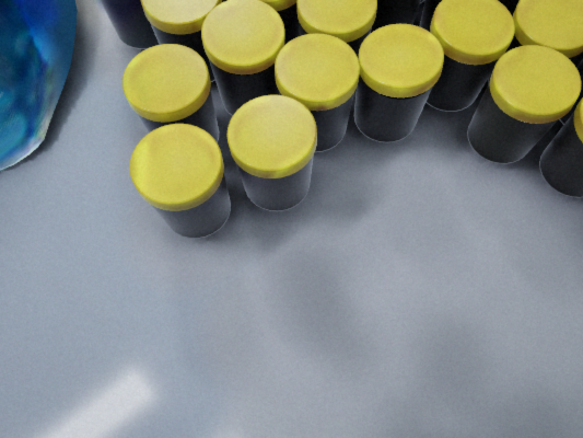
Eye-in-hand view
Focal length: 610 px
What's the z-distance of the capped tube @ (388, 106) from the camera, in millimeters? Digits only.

236

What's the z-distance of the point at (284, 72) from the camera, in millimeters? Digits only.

227

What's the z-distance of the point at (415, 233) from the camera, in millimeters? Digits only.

255

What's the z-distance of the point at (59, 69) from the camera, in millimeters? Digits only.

278

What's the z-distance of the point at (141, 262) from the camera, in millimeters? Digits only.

252

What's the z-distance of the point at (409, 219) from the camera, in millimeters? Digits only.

257

